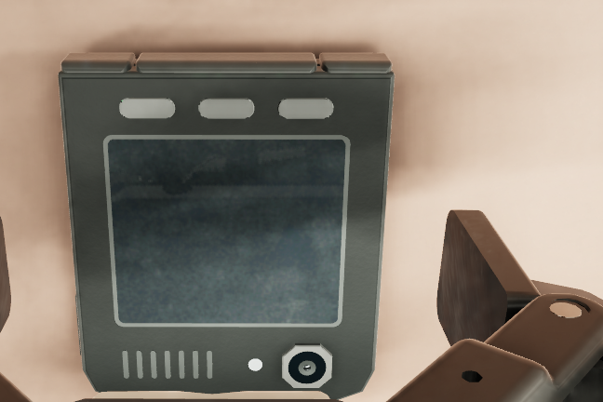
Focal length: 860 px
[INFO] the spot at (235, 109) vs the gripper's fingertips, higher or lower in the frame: higher
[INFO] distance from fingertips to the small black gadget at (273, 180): 0.018m
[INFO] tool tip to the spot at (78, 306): 0.046m
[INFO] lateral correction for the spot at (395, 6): right
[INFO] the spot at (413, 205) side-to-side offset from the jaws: 0.046m to the right
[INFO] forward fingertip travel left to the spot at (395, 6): 0.029m
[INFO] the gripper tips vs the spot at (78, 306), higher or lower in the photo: higher
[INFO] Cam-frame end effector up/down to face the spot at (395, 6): up
